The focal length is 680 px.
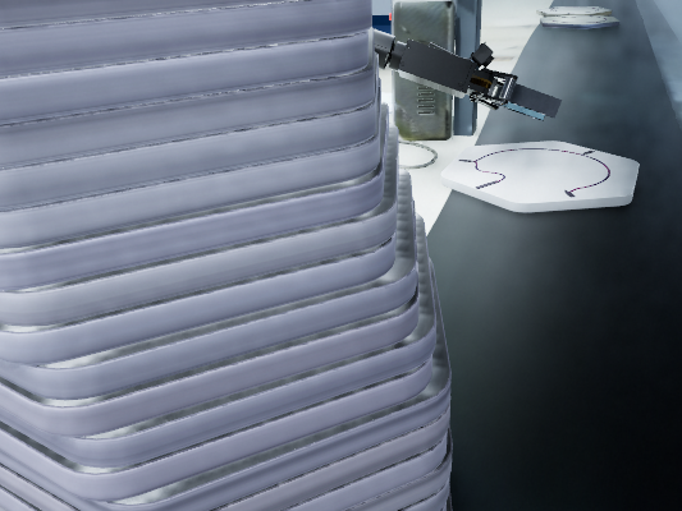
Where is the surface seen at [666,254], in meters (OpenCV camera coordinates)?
(0.332, -0.001, 0.696)

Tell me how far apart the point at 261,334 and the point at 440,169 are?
75.3 centimetres

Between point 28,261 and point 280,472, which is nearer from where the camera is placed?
point 28,261

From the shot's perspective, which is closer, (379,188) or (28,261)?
(28,261)

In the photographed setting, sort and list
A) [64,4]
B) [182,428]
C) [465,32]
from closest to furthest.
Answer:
[64,4]
[182,428]
[465,32]

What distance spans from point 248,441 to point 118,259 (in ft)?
0.275

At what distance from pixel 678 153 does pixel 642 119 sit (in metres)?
0.198

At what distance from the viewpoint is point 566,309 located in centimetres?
60.7

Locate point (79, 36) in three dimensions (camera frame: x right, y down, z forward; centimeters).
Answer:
(-7.7, -6.5, 20.3)

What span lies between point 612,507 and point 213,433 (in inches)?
10.58

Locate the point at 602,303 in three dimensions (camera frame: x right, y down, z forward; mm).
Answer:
(235, 43, 614)

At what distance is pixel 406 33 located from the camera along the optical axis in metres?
1.025

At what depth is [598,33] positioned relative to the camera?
2.056 meters

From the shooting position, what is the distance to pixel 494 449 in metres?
0.450

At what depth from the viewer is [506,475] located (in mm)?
428

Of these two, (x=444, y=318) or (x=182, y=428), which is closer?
(x=182, y=428)

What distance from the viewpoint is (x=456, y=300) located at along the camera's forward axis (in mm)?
630

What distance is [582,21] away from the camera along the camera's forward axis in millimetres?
2225

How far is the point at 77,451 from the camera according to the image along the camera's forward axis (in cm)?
23.8

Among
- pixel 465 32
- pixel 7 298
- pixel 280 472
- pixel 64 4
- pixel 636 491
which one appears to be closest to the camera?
pixel 64 4

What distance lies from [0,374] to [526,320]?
0.450 m

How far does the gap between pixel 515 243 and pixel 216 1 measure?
570 mm

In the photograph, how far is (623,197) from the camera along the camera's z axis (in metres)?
0.812
